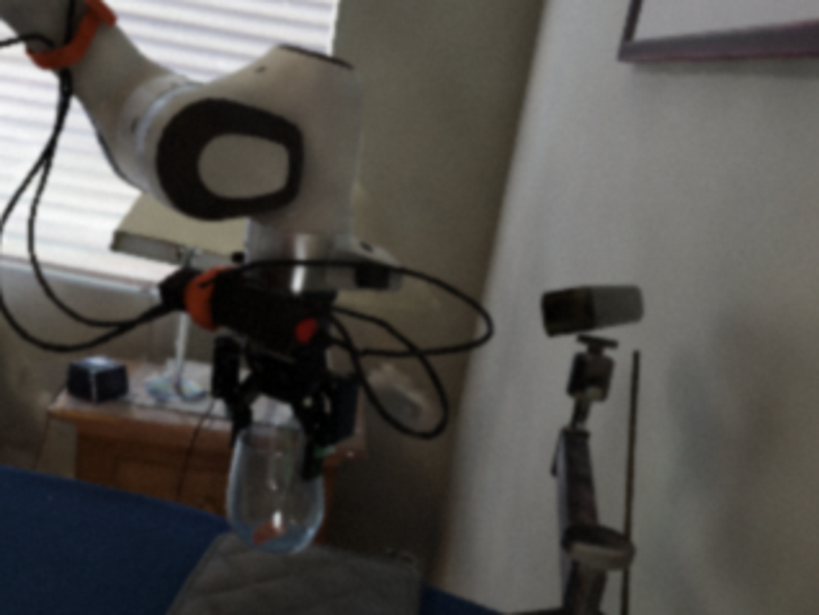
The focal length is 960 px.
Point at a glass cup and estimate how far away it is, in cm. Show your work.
Location: (256, 487)
Opposite edges: (275, 422), (275, 555)
Apparent size = 555 - 422 = 133 px
Real size ~ 12.5 cm
Depth = focal length * real size / apparent size = 960 * 12.5 / 133 = 90.2 cm
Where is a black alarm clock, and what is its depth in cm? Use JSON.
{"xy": [114, 376], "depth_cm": 197.7}
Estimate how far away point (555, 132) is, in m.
1.606
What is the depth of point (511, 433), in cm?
153.6
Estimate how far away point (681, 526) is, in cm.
71.4
